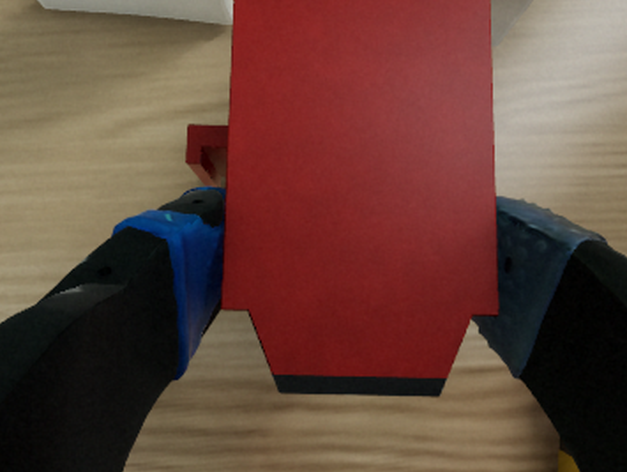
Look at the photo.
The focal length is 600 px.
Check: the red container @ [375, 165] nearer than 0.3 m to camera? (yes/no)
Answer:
yes
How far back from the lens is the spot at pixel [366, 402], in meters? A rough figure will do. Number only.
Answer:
0.19
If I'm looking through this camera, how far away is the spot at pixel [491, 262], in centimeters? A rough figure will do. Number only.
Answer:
10
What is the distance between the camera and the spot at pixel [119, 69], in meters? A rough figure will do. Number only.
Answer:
0.19
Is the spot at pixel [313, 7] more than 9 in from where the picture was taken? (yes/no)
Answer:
no
